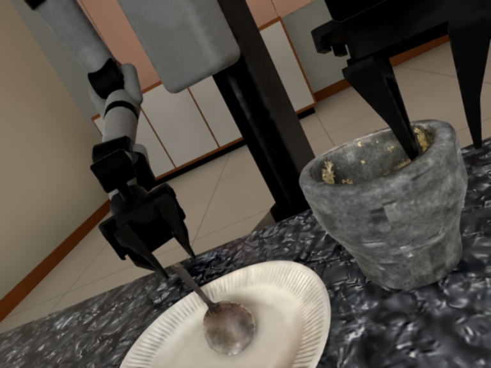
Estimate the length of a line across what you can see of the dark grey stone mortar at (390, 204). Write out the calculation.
Real size: about 12.3 cm
Edge pixels: (369, 132), (416, 288)
Size in pixels = sqrt((416 - 369)^2 + (288 - 132)^2) = 163 px
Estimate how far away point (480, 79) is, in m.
0.197
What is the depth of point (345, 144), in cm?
29.9
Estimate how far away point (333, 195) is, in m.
0.228
